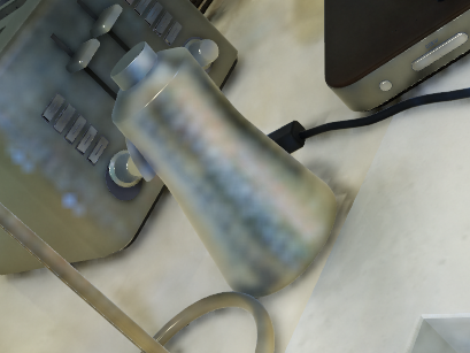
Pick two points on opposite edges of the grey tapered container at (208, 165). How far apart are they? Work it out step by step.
True span: about 17.8 cm
Opposite edges: (112, 69), (309, 266)
Span in the image = sqrt((309 - 112)^2 + (266 - 69)^2) = 279 px
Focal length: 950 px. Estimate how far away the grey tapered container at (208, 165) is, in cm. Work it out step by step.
Distance = focal length * true span / span in the image = 950 * 17.8 / 279 = 60.6 cm
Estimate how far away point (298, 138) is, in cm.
73.7
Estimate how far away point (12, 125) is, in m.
0.782
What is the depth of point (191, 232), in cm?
77.0
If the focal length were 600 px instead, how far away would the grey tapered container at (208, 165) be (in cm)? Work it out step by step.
Distance = focal length * true span / span in the image = 600 * 17.8 / 279 = 38.3 cm
